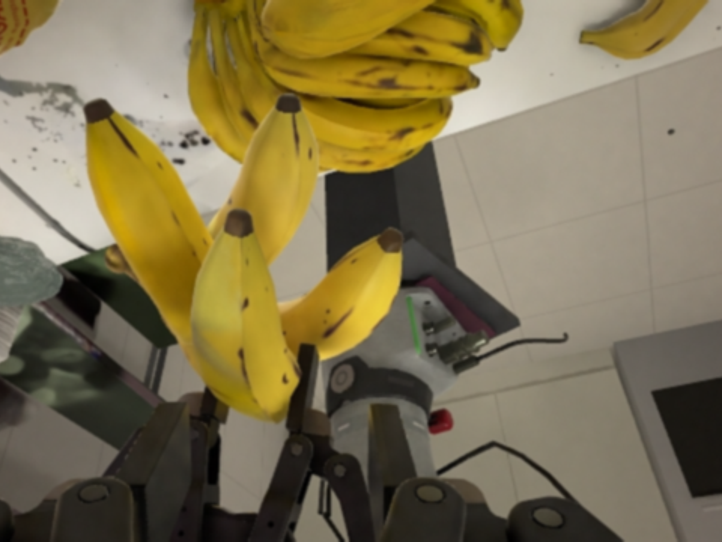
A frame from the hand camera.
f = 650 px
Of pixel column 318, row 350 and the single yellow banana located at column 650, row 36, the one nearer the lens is pixel column 318, row 350.
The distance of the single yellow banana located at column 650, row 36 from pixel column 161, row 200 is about 46.1 cm.
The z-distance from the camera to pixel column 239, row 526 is 25.2 cm.
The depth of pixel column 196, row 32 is 48.0 cm.
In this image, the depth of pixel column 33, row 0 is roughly 42.6 cm.
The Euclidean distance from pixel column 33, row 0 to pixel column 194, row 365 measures 28.1 cm.
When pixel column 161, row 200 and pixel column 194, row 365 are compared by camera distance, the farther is pixel column 194, row 365.
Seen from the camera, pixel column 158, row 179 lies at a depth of 22.8 cm.
